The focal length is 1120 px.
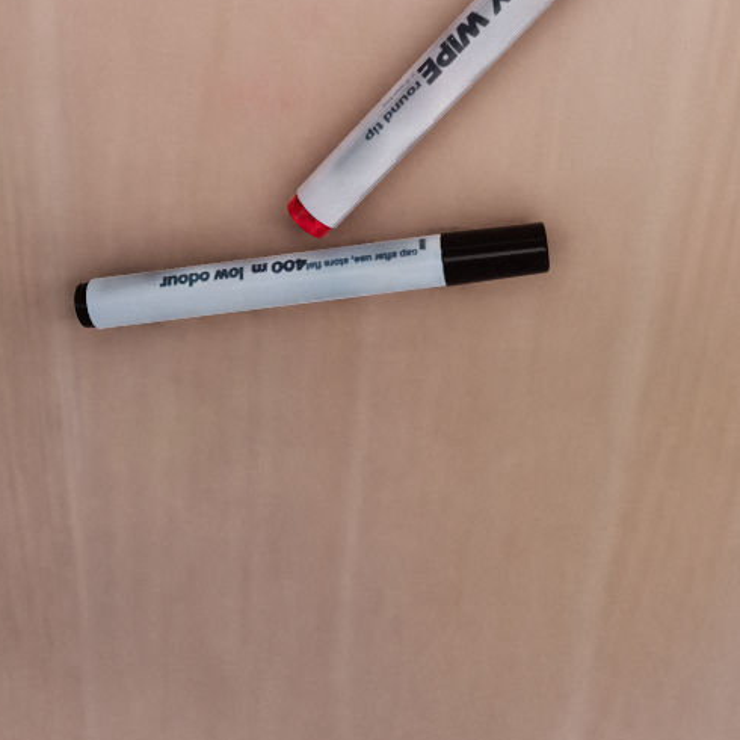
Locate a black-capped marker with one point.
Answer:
[268,274]

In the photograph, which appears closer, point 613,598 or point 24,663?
point 613,598

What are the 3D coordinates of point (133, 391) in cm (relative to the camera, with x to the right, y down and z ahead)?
(-7.8, 0.7, 37.4)

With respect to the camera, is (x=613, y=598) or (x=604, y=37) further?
(x=613, y=598)

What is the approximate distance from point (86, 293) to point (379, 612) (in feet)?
0.511

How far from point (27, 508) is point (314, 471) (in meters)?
0.102

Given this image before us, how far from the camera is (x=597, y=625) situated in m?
0.404

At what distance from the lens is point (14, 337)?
1.207 ft

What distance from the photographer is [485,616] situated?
1.329ft

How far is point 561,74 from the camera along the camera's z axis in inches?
12.57

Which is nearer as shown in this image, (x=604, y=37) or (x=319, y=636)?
(x=604, y=37)

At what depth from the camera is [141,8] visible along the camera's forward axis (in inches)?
12.58

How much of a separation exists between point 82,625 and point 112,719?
0.147 ft

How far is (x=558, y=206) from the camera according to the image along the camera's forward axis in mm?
337

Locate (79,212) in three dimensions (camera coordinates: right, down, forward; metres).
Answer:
(-0.090, -0.049, 0.348)

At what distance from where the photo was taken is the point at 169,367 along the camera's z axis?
36.9 centimetres

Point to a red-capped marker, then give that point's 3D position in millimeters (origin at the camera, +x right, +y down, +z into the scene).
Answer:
(314, 198), at (-16, -50, 324)

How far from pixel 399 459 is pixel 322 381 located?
39 mm

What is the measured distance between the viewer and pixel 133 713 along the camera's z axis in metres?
0.435
